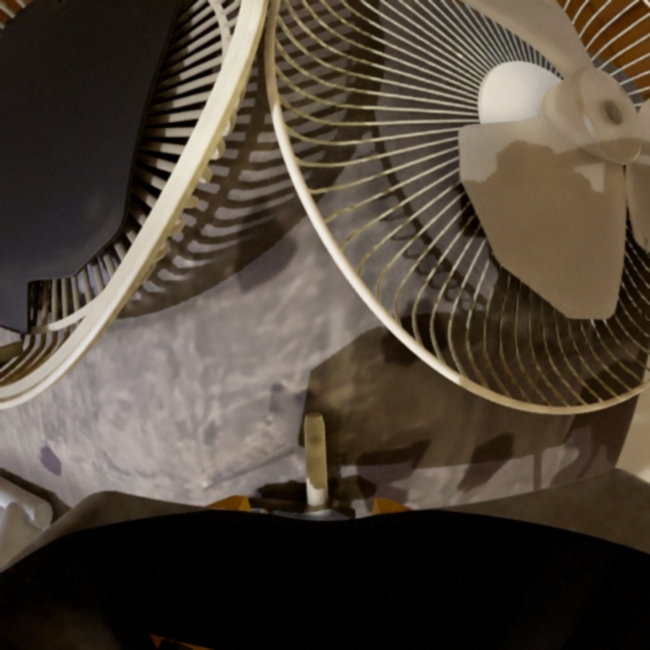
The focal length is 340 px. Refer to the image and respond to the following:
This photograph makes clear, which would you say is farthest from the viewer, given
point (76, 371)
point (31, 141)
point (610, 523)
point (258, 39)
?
point (76, 371)

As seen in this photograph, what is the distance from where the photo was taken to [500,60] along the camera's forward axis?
0.110 metres

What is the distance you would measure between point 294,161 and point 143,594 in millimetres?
88

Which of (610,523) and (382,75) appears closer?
(610,523)

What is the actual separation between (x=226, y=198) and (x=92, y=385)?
0.117 metres

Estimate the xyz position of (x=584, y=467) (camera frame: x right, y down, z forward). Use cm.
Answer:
(16.3, 9.0, 15.5)

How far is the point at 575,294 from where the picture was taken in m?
0.104

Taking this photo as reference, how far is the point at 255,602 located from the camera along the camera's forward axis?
0.015 m

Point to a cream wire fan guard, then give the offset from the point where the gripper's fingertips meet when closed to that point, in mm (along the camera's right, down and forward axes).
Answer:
(527, 83), offset (101, -176, 6)

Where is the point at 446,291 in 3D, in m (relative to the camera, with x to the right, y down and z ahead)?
(0.051, -0.014, 0.136)

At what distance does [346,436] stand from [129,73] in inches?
7.27

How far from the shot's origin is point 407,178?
127 millimetres

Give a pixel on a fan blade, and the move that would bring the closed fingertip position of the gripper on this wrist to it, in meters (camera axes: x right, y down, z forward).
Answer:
(554,165), offset (0.098, -0.126, -0.001)

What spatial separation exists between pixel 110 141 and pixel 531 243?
0.543ft

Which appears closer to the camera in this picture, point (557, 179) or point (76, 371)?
point (557, 179)

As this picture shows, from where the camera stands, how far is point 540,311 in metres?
0.131

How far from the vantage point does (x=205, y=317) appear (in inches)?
5.43

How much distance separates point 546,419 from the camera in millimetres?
148

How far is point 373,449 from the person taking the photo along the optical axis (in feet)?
0.491
